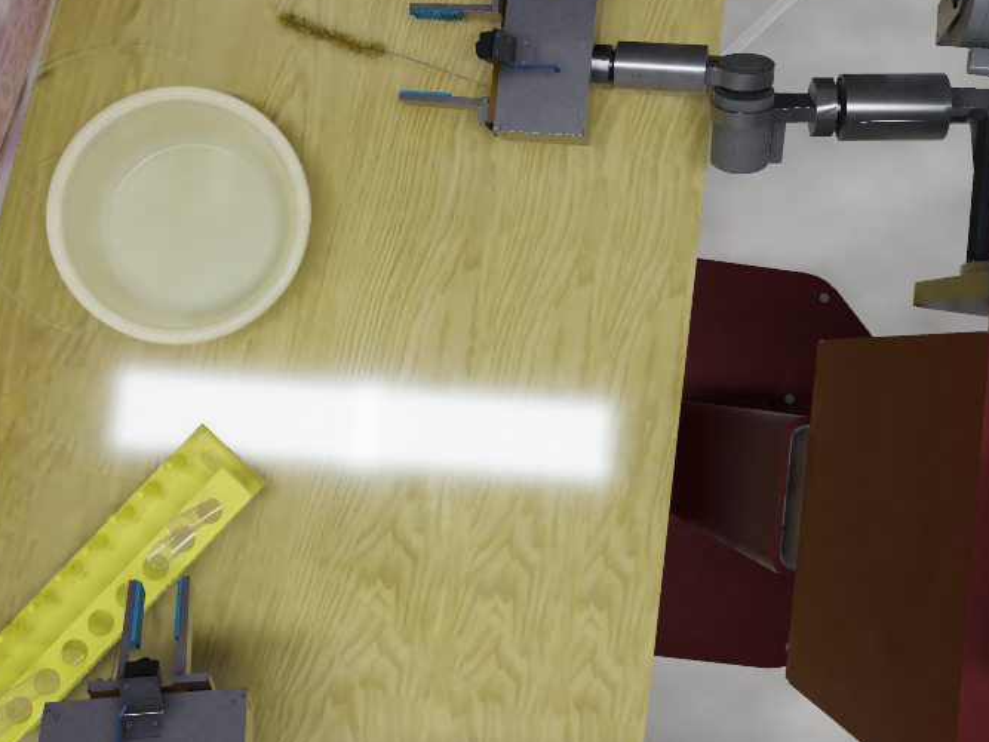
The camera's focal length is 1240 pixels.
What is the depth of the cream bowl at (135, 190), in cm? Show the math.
True size ≈ 22.8 cm
Opposite edges: (46, 215), (311, 215)
Apparent size = 311 - 46 = 265 px
Distance = focal length · true size / apparent size = 1240 · 22.8 / 265 = 106.7 cm
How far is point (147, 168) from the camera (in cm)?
116.4
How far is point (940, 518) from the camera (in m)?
0.72
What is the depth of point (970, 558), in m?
0.68
